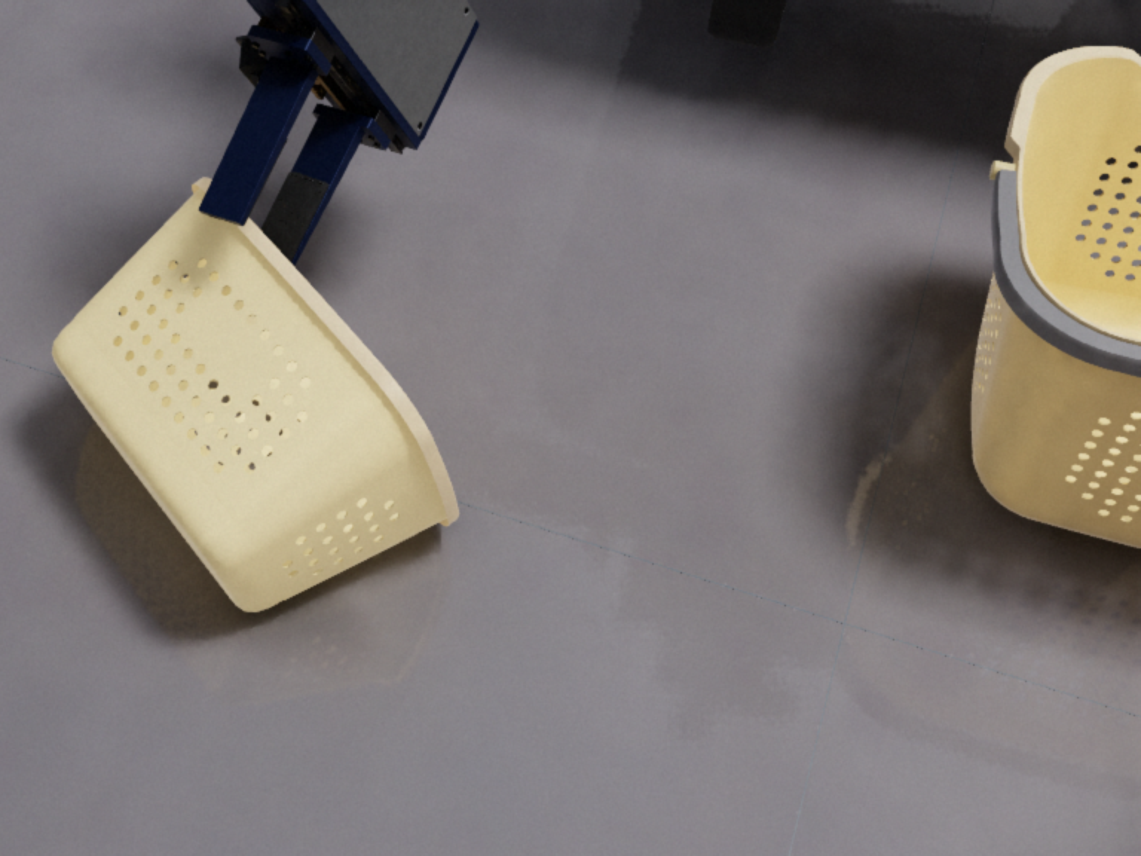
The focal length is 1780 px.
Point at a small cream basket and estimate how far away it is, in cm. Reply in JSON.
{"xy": [141, 384], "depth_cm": 91.4}
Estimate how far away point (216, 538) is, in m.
0.868
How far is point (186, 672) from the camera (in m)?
0.913
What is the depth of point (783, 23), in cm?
125.2
